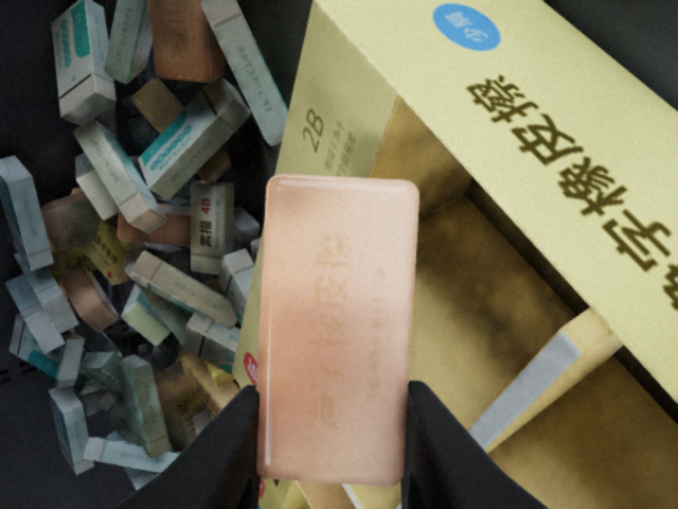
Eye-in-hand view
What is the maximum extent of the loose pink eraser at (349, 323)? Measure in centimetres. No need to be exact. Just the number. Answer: 5
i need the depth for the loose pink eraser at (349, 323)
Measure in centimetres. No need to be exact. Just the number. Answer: 11
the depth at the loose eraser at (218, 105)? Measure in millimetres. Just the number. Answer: 278
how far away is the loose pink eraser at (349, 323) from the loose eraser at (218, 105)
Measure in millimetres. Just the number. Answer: 194
